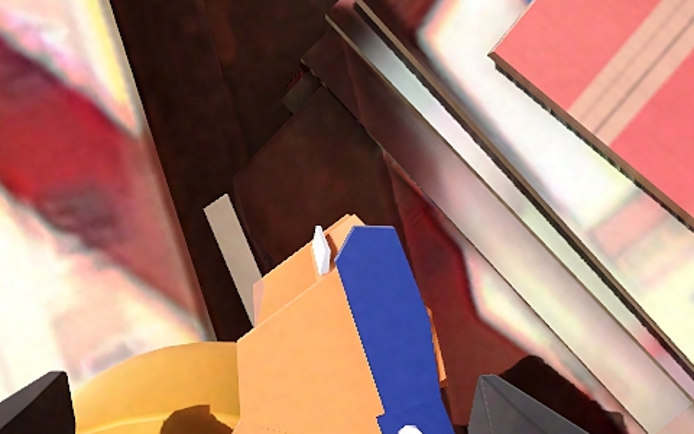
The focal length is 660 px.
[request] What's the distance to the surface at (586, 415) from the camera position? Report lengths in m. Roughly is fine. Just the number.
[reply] 0.36
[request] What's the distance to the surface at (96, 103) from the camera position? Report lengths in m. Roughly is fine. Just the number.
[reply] 0.18
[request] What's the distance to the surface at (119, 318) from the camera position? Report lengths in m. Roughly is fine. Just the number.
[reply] 0.19
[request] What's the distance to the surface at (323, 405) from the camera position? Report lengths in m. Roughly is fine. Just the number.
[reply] 0.13
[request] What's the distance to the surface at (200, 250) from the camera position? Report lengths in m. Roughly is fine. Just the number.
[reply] 0.20
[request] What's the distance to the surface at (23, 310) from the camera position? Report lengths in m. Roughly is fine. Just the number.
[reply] 0.19
